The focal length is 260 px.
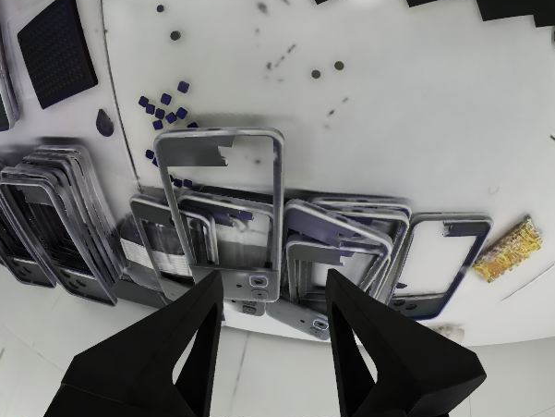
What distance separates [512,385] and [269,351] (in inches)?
20.18

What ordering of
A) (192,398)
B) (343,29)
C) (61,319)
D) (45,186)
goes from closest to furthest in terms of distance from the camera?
1. (192,398)
2. (343,29)
3. (45,186)
4. (61,319)

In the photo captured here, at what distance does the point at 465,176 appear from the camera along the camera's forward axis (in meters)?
0.161

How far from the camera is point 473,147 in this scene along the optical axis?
14.6 cm

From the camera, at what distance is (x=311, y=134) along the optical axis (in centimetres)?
16.5

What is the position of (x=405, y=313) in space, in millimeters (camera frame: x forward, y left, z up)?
(284, -163, -130)

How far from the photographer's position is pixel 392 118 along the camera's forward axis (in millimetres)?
148

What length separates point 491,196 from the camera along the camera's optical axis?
0.546 feet

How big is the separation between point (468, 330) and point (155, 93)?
1.685 feet

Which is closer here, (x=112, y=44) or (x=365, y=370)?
(x=365, y=370)

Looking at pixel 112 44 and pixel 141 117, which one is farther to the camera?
pixel 141 117

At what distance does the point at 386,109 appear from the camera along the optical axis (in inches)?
5.70

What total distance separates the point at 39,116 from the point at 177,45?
0.177m

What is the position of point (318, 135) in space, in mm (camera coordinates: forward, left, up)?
(164, -26, 47)

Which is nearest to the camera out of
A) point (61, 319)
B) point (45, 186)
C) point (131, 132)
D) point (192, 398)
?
point (192, 398)

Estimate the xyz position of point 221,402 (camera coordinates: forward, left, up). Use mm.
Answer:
(297, 78, -277)

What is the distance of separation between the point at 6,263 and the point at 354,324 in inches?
16.50

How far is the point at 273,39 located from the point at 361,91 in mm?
59

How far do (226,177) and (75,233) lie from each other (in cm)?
14.1

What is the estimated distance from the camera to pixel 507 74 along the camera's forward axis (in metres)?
0.107

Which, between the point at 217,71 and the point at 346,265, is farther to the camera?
the point at 346,265

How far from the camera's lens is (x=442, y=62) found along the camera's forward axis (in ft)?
0.383

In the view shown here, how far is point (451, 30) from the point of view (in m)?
0.103
